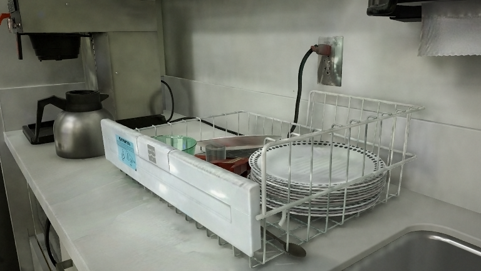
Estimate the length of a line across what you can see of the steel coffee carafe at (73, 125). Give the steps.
True size ≈ 20.1 cm
Edge pixels: (69, 159), (79, 90)
Apparent size = √((79 - 69)² + (159 - 90)²) = 70 px
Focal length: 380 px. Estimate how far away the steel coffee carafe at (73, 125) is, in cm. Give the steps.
Depth = focal length × true size / apparent size = 380 × 20.1 / 70 = 109.1 cm
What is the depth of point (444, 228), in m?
0.65
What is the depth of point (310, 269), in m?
0.53
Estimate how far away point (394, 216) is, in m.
0.68
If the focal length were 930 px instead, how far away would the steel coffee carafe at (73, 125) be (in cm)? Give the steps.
Depth = focal length × true size / apparent size = 930 × 20.1 / 70 = 267.0 cm
